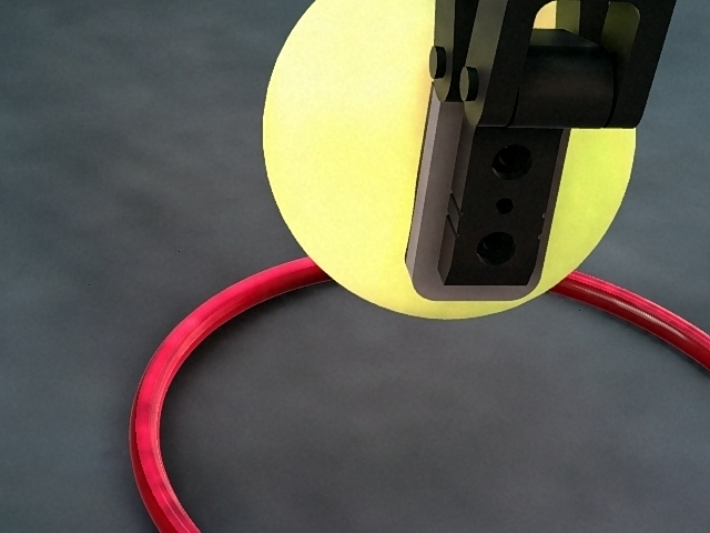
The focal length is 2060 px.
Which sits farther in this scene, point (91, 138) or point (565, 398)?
point (91, 138)

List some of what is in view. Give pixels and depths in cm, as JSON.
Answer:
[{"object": "red ring", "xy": [155, 500], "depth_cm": 35.8}]

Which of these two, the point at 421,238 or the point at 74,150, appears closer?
the point at 421,238

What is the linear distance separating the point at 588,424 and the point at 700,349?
3.5cm

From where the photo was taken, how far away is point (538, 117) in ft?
0.964

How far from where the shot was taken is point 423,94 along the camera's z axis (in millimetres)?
332

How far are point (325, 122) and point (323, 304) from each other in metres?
0.090

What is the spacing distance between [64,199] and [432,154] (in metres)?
0.143

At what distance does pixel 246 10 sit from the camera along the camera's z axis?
53.3cm

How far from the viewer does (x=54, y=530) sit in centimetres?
35.6

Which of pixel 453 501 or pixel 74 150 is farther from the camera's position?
pixel 74 150

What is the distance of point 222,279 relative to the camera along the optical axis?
16.82 inches

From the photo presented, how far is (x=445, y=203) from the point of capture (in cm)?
32.9

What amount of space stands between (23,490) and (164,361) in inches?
1.63

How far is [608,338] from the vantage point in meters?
0.427

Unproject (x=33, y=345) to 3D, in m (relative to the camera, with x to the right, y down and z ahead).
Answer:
(-0.062, 0.015, 0.400)

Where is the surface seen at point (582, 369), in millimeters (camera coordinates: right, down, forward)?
(46, 21, 417)

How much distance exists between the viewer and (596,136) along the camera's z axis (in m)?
0.342
